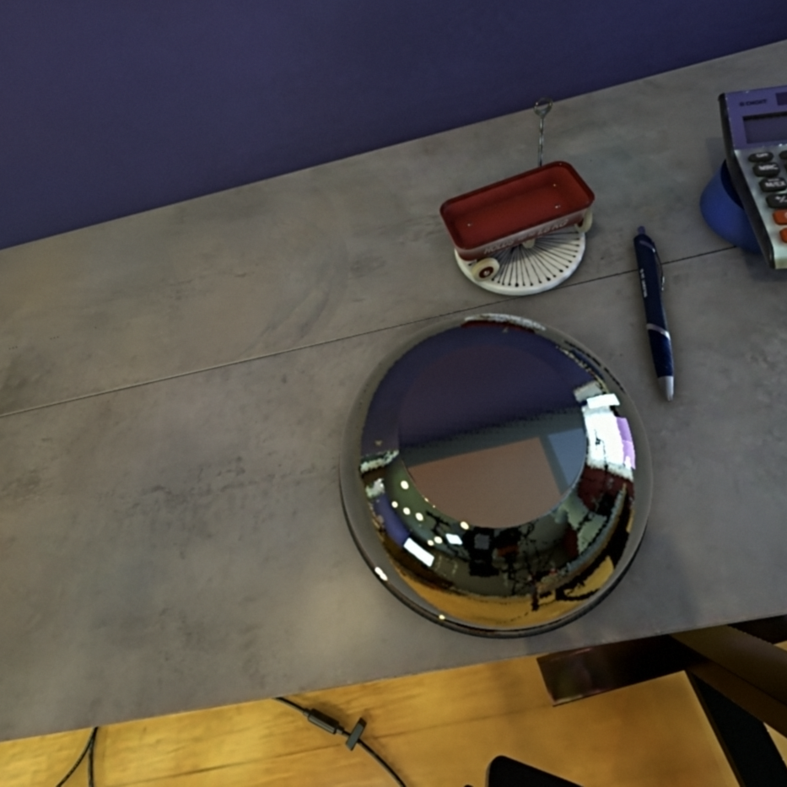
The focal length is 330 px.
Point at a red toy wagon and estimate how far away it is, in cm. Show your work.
Position in the image: (522, 199)
Edge pixels: (444, 223), (568, 162)
Apparent size = sqrt((568 - 444)^2 + (223 - 162)^2) = 138 px
Physical size ≈ 10.0 cm
Depth = focal length * physical size / apparent size = 330 * 10.0 / 138 = 23.9 cm
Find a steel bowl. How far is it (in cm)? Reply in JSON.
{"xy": [499, 502], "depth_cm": 13.3}
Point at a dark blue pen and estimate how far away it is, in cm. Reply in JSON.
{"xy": [650, 304], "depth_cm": 22.8}
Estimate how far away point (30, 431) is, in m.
0.275
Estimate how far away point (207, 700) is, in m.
0.187
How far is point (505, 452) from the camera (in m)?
0.140
